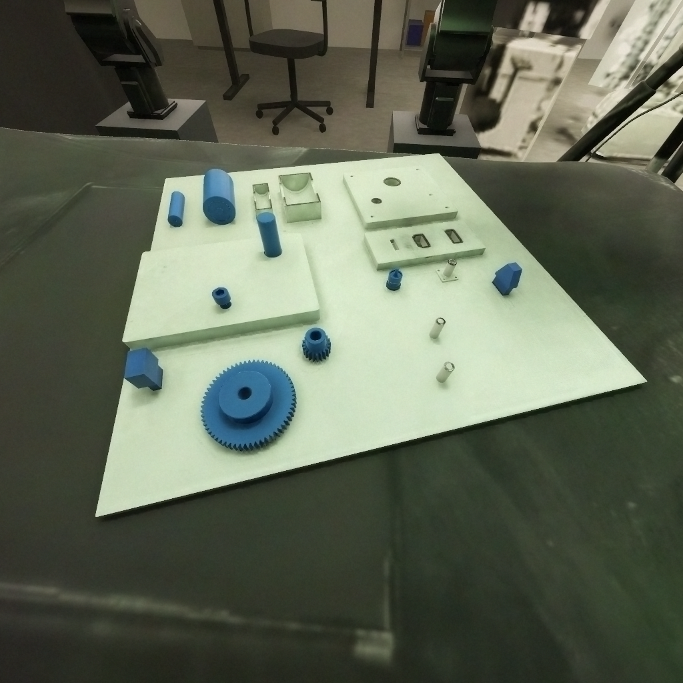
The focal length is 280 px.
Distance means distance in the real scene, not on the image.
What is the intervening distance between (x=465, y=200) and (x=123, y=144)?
50.3cm

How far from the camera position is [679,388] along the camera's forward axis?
0.22 m

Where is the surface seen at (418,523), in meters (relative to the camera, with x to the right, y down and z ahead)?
(0.046, 0.108, 0.168)

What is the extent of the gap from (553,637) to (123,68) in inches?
31.07

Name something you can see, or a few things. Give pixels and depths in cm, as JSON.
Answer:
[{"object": "large blue gear", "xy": [257, 407], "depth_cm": 17.8}, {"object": "blue block", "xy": [507, 280], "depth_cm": 25.1}, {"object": "small blue gear", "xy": [313, 343], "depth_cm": 20.5}, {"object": "light stand", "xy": [617, 116], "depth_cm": 46.0}, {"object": "thin blue cylinder", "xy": [177, 211], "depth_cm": 30.7}, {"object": "thick blue cylinder", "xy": [219, 196], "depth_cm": 29.0}]

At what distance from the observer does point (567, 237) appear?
1.067 feet

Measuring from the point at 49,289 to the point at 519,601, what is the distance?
42.8 centimetres

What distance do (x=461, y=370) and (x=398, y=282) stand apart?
9.4cm

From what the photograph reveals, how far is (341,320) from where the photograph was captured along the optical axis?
9.59 inches

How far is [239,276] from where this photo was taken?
25.2cm

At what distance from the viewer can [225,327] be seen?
223mm

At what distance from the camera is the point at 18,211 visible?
33.3 centimetres

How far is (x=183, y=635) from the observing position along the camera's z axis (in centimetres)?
14.0

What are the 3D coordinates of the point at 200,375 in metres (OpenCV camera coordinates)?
(-0.105, 0.026, 0.212)

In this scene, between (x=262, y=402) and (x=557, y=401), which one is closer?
(x=262, y=402)

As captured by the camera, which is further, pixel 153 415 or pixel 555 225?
pixel 555 225

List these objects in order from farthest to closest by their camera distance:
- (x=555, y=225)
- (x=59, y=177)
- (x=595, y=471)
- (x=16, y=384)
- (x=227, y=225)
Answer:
(x=59, y=177) > (x=555, y=225) > (x=227, y=225) > (x=16, y=384) > (x=595, y=471)

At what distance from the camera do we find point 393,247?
28.6 cm
